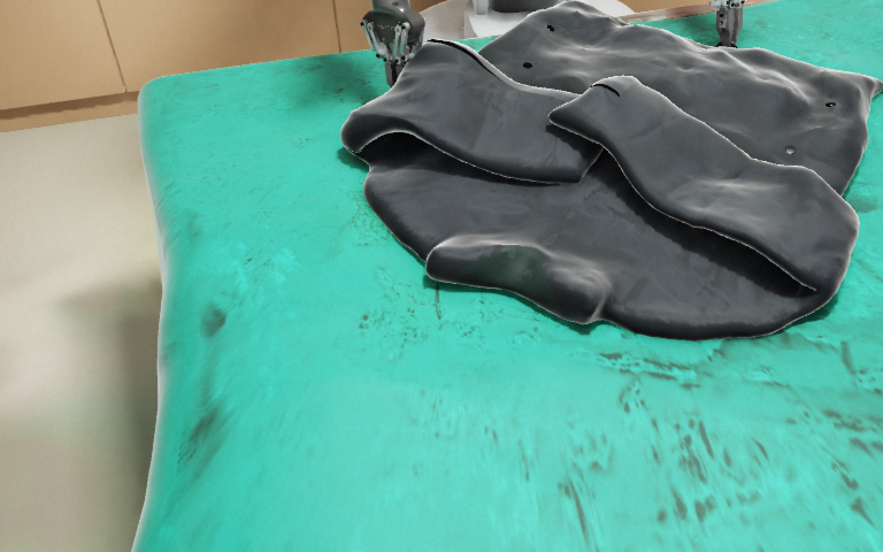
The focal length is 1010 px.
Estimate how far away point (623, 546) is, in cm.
88.7
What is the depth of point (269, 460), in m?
0.951
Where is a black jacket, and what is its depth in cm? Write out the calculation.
Pixel: (558, 108)
Edges: (362, 105), (857, 234)
Span in pixels = sqrt((857 - 362)^2 + (234 - 105)^2) = 512 px
Actual span: about 59.5 cm
Distance = focal length * actual span / span in pixels = 1010 * 59.5 / 512 = 117.4 cm
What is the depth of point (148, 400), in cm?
173.7
